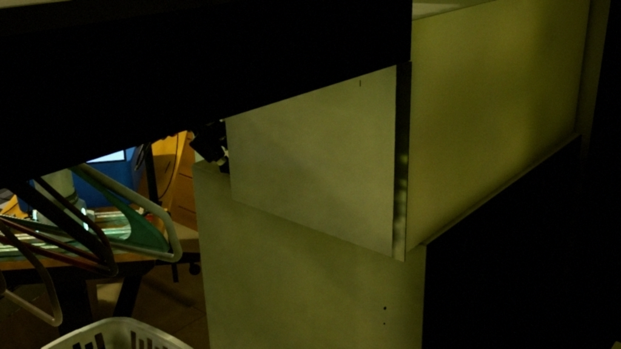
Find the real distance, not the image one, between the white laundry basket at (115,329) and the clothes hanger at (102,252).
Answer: Estimated: 1.36 metres.
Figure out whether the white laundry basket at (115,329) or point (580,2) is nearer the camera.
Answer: Point (580,2).
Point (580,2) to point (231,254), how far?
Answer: It's about 0.99 metres.
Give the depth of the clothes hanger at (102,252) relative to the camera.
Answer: About 0.60 metres.
